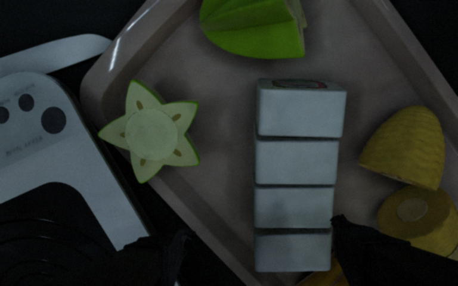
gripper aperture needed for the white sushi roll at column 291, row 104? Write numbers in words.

Thirty-nine millimetres

